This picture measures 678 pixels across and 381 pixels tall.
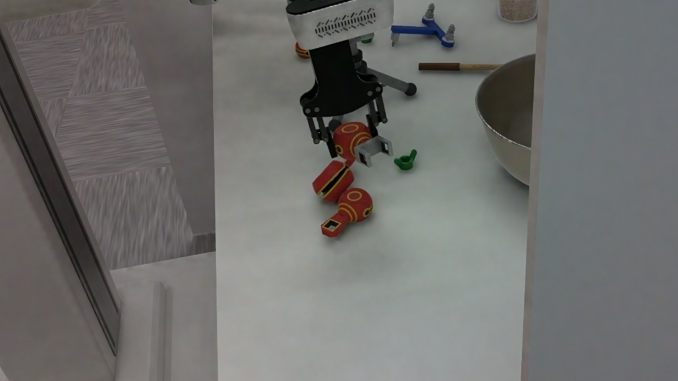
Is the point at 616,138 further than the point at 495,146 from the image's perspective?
No

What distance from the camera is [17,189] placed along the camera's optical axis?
102.9 centimetres

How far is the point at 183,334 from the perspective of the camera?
1.40 metres

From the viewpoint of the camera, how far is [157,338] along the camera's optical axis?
1.36m

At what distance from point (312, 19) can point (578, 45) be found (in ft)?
1.32

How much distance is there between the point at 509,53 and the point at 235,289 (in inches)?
22.71

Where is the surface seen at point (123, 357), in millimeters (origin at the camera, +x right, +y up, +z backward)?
(-358, -277, -1326)

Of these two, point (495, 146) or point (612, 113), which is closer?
point (612, 113)

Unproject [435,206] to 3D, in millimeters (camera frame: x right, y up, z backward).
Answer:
(114, -19, -937)

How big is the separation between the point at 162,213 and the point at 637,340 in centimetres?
181.0

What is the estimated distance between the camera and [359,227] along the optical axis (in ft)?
3.03

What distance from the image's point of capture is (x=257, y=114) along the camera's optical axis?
3.727 ft

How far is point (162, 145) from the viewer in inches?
95.68

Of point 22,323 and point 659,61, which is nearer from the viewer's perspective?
point 659,61

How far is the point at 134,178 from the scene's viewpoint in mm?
2317

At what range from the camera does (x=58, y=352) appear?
47.91 inches

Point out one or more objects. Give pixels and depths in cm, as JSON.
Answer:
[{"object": "mallet", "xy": [447, 67], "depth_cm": 115.6}, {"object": "block", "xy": [348, 144], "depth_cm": 88.5}]

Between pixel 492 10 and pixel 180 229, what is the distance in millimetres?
1127
